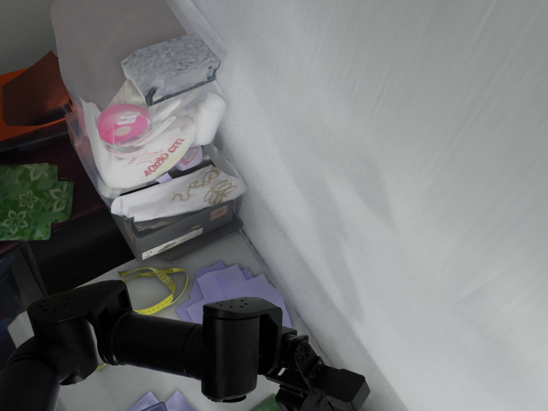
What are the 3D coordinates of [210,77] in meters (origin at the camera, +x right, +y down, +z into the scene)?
(-0.114, -0.231, 1.239)

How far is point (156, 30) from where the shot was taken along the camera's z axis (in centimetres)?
128.6

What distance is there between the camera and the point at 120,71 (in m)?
1.25

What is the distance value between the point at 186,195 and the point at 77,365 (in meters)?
0.51

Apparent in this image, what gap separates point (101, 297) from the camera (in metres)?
0.98

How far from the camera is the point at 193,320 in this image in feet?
4.71

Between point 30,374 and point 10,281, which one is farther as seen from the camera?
point 10,281

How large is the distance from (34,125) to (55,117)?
49mm

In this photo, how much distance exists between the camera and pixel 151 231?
1380mm

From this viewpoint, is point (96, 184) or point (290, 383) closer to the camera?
point (290, 383)

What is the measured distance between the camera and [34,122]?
152.6 cm

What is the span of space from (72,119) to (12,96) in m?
0.18

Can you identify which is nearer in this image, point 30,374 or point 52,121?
point 30,374

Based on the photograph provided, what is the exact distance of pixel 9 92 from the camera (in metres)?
1.54

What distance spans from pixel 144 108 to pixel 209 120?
148 mm

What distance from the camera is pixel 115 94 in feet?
4.20

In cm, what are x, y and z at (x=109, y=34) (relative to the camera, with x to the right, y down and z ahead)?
(-30.2, -31.5, 126.2)
